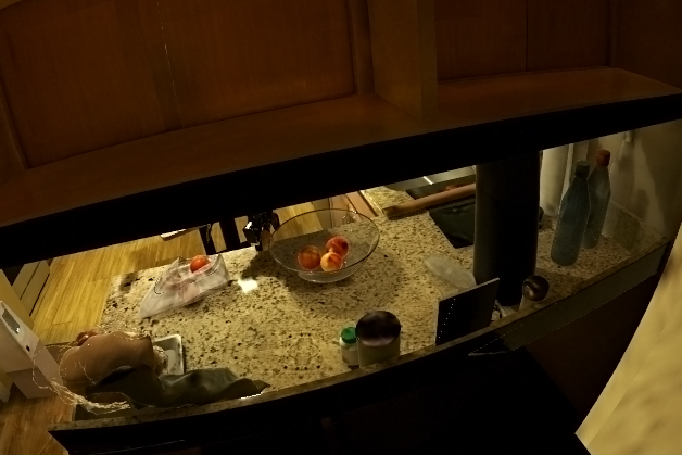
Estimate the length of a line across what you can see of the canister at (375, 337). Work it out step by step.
Physical span ≈ 8.1 cm
Endpoints: (356, 340), (400, 335)
Apparent span = sqrt((400 - 356)^2 + (340 - 335)^2) = 44 px
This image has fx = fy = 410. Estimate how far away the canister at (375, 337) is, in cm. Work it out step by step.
Depth = focal length * physical span / apparent span = 410 * 8.1 / 44 = 75.5 cm
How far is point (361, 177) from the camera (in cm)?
49.2
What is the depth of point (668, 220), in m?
0.83
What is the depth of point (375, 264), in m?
1.11
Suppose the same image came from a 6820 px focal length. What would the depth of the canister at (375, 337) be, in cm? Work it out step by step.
Depth = focal length * physical span / apparent span = 6820 * 8.1 / 44 = 1255.5 cm
